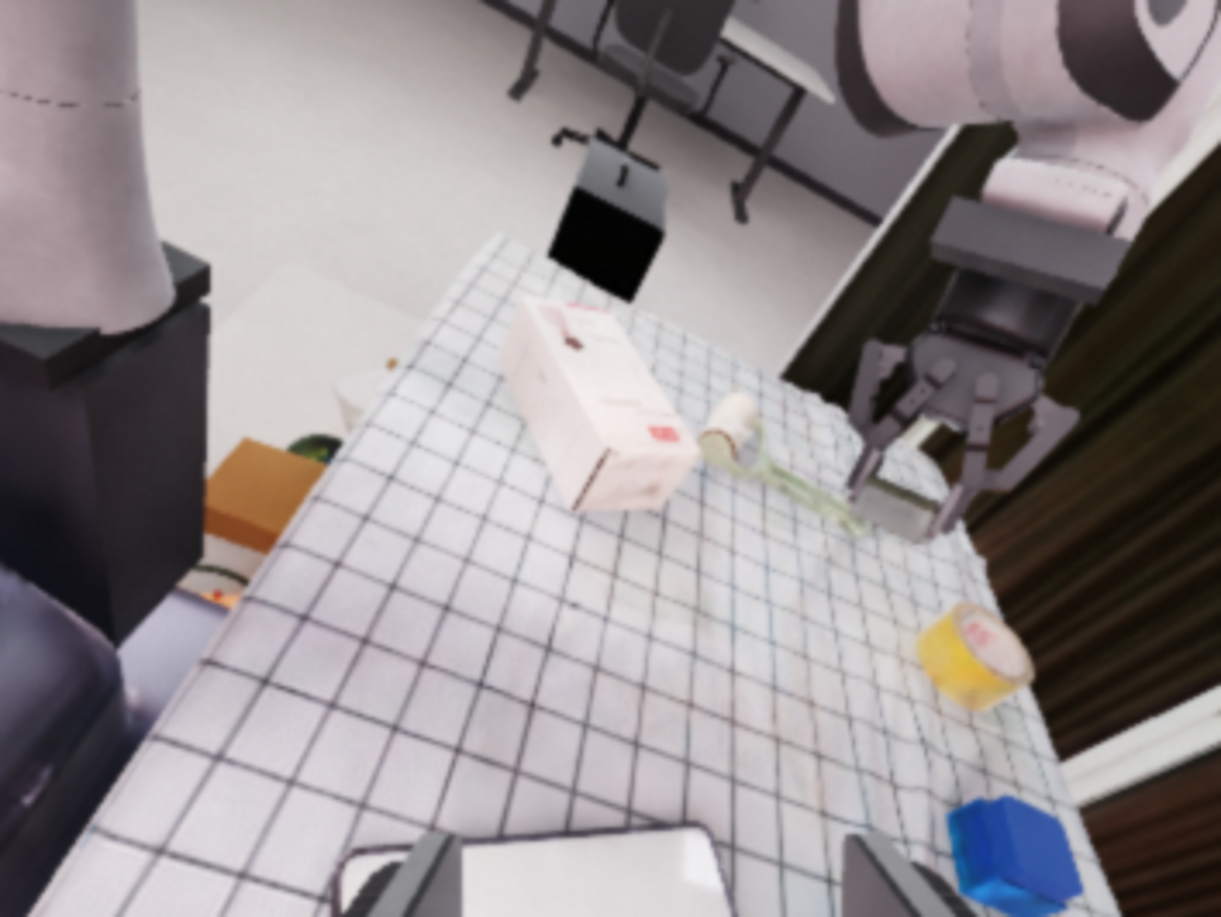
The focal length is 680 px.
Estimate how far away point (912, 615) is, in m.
0.709
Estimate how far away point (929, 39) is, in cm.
36.5
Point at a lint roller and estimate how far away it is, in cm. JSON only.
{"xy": [722, 425], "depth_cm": 69.8}
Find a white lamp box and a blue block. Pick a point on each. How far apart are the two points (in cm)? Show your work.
White lamp box: pixel (560, 370), depth ≈ 57.4 cm
Blue block: pixel (1029, 860), depth ≈ 47.1 cm
Difference in the image plane ≈ 49.7 cm
Depth difference = 57.4 − 47.1 = 10.3 cm
Distance = √(difference in the image plane² + depth difference²) = √(49.7² + 10.3²) = 50.8 cm
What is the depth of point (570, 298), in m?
0.833
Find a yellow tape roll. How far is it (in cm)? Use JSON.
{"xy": [974, 636], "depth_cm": 68.8}
